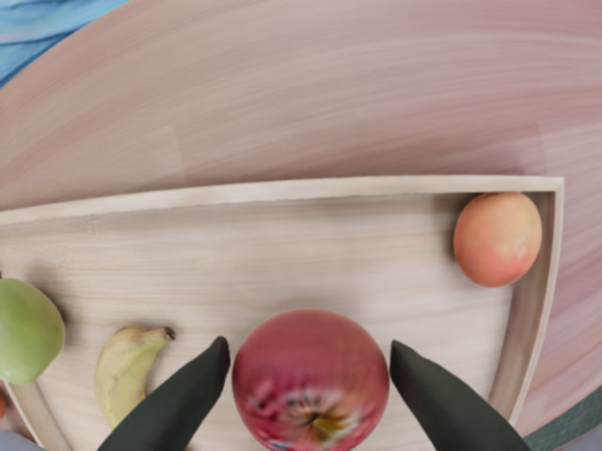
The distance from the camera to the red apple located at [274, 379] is 4.2 in.
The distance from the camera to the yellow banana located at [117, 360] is 5.8 in.
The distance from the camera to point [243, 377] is 4.5 in.
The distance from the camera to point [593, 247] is 6.8 in.
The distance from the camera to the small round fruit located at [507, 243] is 4.9 in.
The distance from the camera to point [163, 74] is 6.0 in.
